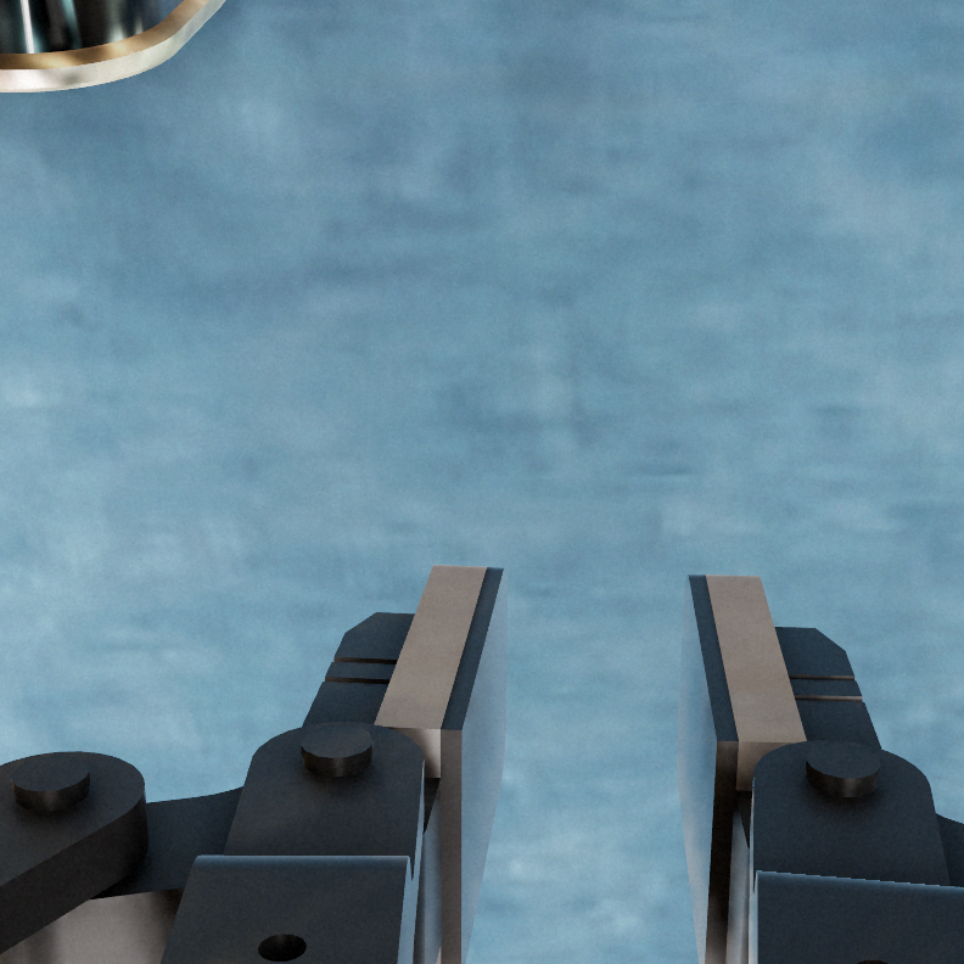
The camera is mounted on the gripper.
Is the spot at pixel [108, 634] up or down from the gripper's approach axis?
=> down
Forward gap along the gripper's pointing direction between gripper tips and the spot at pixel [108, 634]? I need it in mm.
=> 103
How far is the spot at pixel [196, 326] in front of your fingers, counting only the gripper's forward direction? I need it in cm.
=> 8.6
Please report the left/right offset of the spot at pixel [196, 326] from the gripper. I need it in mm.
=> left 57
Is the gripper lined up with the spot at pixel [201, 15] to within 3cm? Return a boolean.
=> False
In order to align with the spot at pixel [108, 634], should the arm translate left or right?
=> left
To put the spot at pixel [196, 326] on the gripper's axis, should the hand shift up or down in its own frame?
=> up
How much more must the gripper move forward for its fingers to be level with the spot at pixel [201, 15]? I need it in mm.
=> 44
